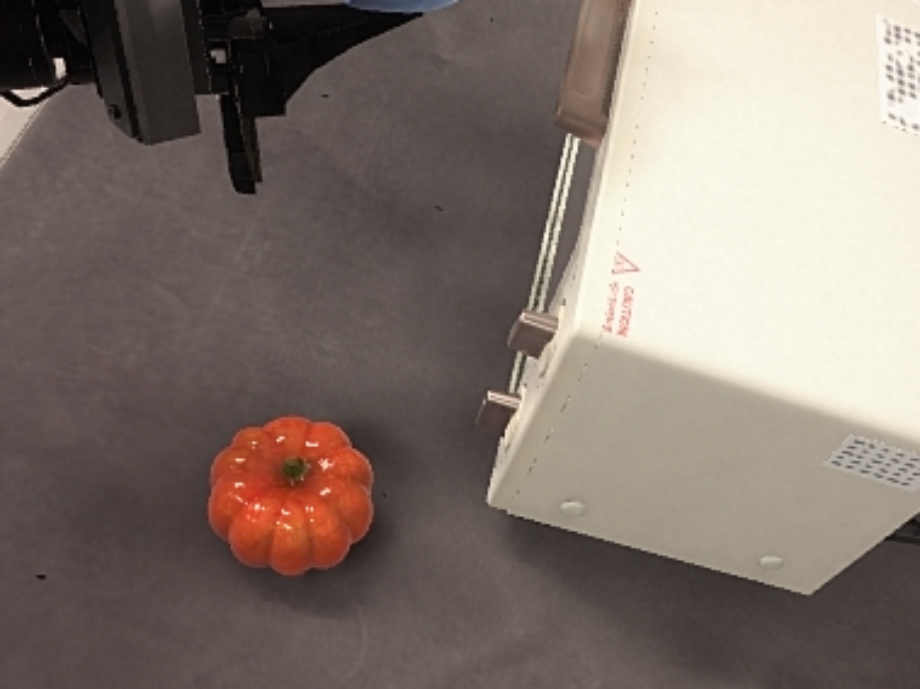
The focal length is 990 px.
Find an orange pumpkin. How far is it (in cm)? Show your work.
Position in the image: (285, 503)
Edge pixels: (211, 496), (368, 496)
Size in the image = 368 − 211 = 157 px
Real size ≈ 7.6 cm
Distance from the camera = focal length × real size ÷ size in the image = 990 × 7.6 ÷ 157 = 47.9 cm
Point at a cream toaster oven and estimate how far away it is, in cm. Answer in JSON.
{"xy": [739, 331], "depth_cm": 44.1}
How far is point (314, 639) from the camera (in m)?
0.514
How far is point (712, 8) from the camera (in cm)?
56.7
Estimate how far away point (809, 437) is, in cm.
45.5
